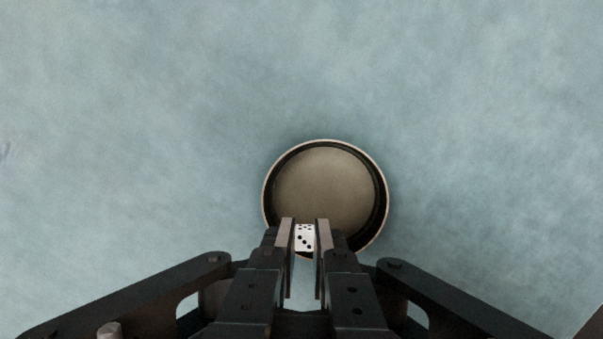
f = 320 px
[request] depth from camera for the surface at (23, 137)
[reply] The z-distance from the camera to the surface at (23, 137) is 221 millimeters.
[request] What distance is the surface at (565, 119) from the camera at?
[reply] The z-distance from the camera to the surface at (565, 119) is 208 millimeters.
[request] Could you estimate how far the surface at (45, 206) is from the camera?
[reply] From the viewpoint of this photo, the surface at (45, 206) is 230 millimeters away.
